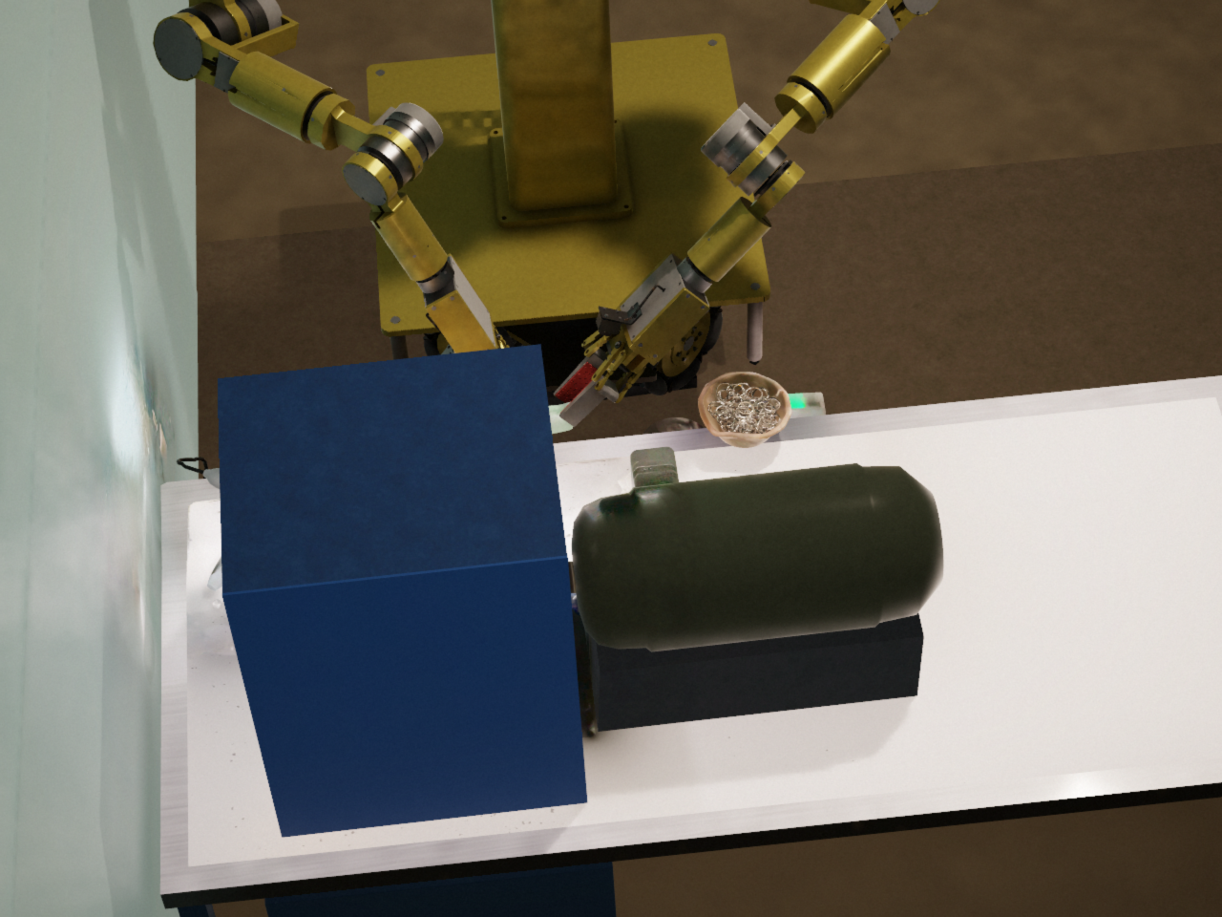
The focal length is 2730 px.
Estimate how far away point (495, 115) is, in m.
3.708
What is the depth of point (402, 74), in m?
3.764
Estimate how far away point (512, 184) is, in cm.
354.2
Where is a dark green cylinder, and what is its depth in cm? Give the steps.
Position in the image: (698, 532)
Edge pixels: (574, 577), (942, 536)
Apparent span = √((942 − 574)² + (577 − 536)²) = 370 px
Physical span ≈ 38.7 cm
Depth = focal length × physical span / apparent span = 2730 × 38.7 / 370 = 285.5 cm
